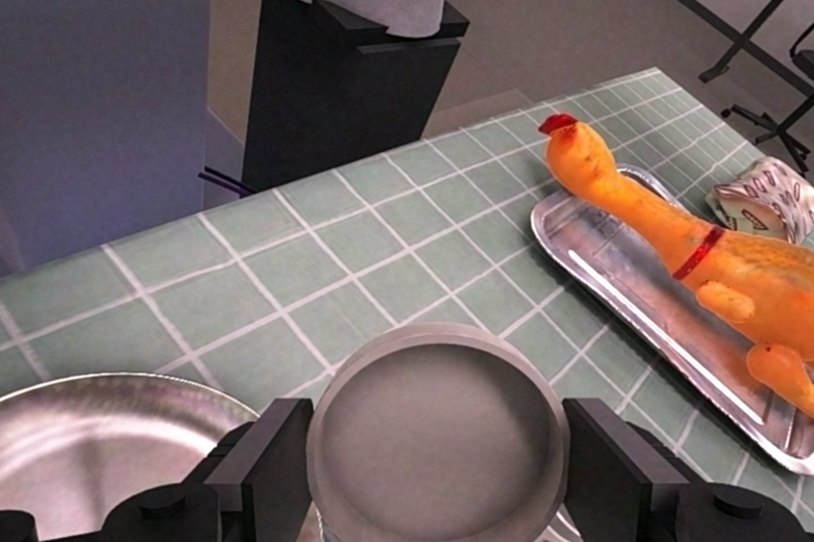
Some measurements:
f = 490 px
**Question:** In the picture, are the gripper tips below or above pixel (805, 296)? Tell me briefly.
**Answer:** In the picture, the gripper tips are below pixel (805, 296).

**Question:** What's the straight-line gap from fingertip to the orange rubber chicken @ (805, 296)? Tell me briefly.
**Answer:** 32.2 cm from the fingertips.

